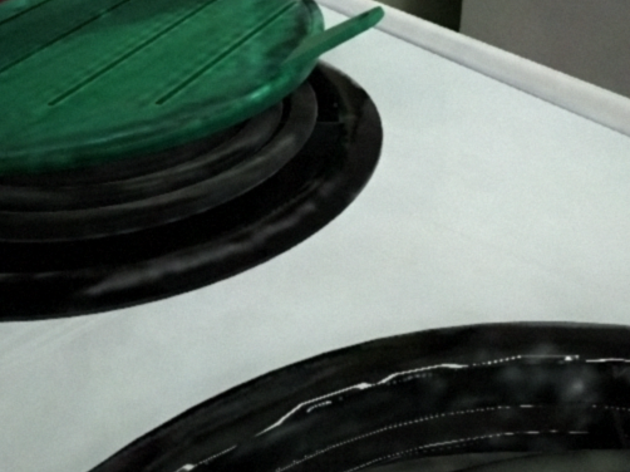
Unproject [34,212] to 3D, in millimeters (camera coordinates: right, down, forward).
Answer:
(-72, -6, 182)

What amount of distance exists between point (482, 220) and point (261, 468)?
3.71 inches

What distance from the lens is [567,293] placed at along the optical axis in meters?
0.170

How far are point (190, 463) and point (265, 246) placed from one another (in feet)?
0.221

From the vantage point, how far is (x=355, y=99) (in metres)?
0.252

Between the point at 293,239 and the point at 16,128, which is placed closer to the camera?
the point at 293,239

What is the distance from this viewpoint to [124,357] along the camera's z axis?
0.155 m

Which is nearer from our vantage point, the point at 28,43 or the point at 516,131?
the point at 516,131

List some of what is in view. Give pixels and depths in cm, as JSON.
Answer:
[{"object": "burner", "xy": [42, 211], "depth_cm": 18.7}]

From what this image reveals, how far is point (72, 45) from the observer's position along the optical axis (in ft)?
0.861

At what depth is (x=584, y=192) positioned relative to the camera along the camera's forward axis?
206 millimetres

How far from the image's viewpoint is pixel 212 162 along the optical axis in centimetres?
20.2

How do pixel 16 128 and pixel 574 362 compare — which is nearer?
pixel 574 362

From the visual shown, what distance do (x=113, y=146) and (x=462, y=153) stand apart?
0.349 feet

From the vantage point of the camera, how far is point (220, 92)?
22.4 centimetres

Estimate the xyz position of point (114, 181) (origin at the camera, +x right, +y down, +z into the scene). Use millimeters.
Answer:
(-56, -15, 198)

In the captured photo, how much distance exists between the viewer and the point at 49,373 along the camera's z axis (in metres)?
0.151
